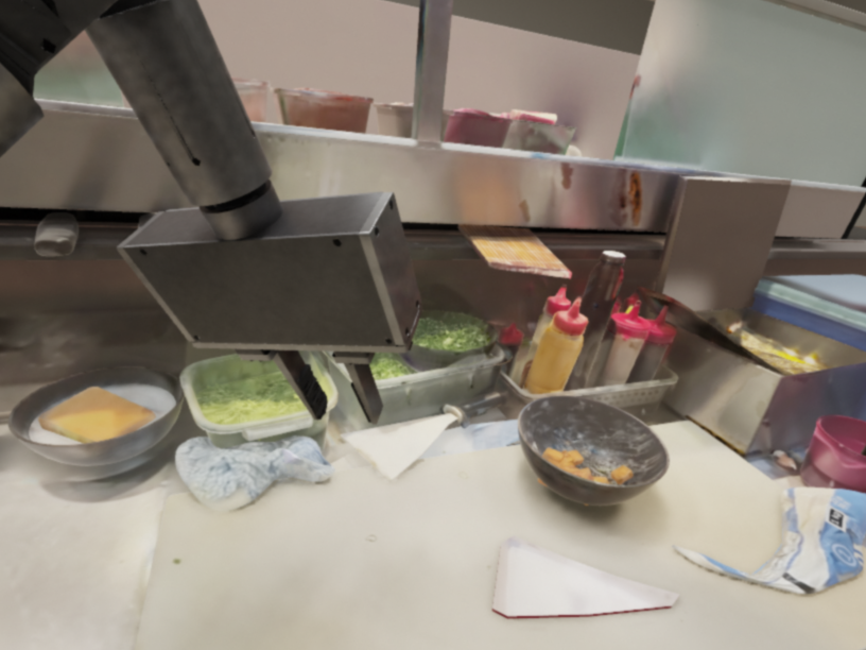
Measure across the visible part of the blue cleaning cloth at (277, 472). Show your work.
Actual size ≈ 16.4 cm
Edges: (179, 474), (334, 472)
Size in pixels = √((334 - 179)² + (474 - 472)²) = 155 px
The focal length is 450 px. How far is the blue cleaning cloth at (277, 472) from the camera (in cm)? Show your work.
Depth = focal length × actual size / size in pixels = 450 × 16.4 / 155 = 47.6 cm
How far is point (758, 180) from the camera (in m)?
0.762
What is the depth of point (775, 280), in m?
0.850
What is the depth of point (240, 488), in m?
0.472
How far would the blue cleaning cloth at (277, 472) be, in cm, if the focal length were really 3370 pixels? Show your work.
Depth = focal length × actual size / size in pixels = 3370 × 16.4 / 155 = 356.6 cm
